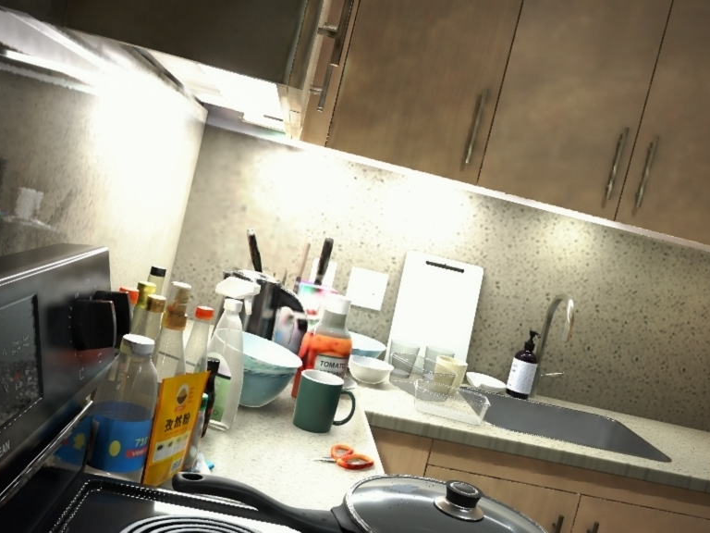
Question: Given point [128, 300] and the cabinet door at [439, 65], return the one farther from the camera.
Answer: the cabinet door at [439, 65]

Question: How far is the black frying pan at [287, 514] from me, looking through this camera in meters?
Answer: about 0.82 m

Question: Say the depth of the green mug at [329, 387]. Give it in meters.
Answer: about 1.52 m

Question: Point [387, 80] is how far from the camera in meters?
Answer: about 2.02 m

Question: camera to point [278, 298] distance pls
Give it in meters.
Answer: about 1.82 m

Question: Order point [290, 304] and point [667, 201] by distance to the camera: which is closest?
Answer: point [290, 304]

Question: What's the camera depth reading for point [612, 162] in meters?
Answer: about 2.08 m

